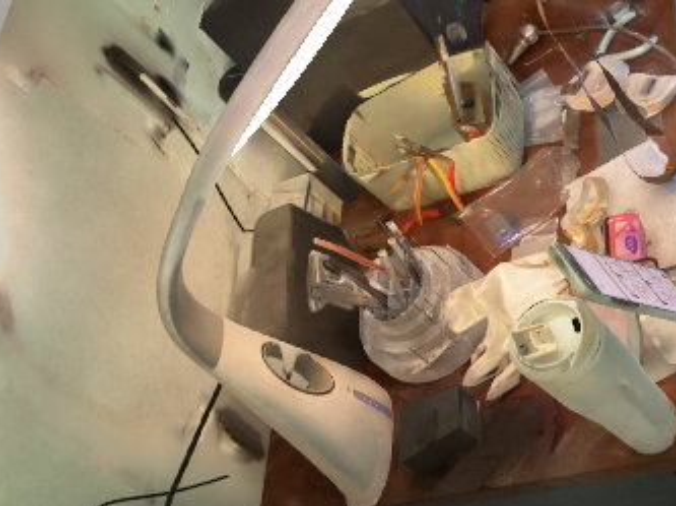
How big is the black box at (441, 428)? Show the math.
True size ≈ 9.4 cm
Opposite edges: (400, 445), (478, 414)
Size in the image = √((478 − 400)² + (445 − 414)²) = 84 px
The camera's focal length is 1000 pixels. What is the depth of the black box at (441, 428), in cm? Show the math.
Depth = focal length × true size / size in the image = 1000 × 9.4 / 84 = 111.9 cm
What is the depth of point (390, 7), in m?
1.245
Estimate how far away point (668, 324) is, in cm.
106.5
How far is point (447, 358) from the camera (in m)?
1.157
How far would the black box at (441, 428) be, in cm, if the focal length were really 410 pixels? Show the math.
Depth = focal length × true size / size in the image = 410 × 9.4 / 84 = 45.9 cm
